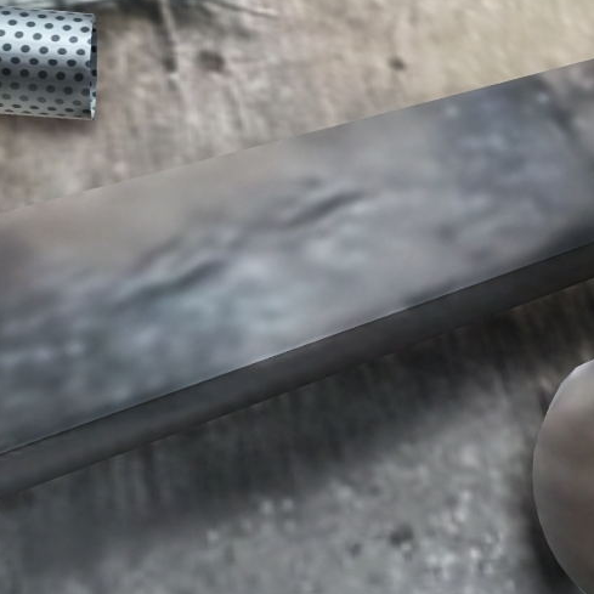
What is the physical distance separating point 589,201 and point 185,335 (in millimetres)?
128

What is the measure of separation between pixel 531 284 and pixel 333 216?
7.0 centimetres

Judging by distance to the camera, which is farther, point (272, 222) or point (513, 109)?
point (513, 109)

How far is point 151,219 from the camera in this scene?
222 millimetres

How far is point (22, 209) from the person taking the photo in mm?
217

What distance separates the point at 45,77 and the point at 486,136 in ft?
0.440

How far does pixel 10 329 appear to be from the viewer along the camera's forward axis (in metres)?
0.203

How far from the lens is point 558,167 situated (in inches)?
10.00

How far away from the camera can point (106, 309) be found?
0.687 feet

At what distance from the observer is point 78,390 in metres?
0.200

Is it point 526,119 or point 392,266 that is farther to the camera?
point 526,119

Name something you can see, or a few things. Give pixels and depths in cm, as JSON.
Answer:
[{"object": "long rectangular bar", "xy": [97, 304], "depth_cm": 20.9}]

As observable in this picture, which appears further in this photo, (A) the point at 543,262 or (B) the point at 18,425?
(A) the point at 543,262

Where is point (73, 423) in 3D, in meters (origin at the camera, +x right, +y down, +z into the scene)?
(-0.053, 0.030, 0.197)

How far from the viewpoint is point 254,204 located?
22.9 cm

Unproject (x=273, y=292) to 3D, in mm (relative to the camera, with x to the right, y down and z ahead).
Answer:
(-6, -1, 220)

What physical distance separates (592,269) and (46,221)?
0.564 feet

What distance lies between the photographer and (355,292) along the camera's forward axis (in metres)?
0.225
